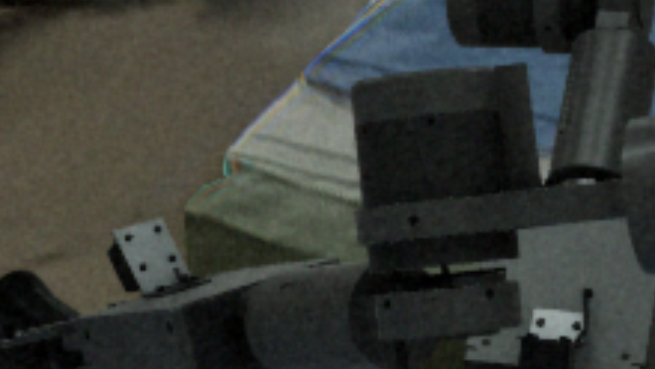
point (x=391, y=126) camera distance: 100.2 cm
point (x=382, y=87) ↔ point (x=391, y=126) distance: 1.5 cm
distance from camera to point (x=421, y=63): 243.1 cm
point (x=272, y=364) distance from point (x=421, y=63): 134.0 cm
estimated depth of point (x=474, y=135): 100.2 cm
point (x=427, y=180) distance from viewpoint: 99.7 cm
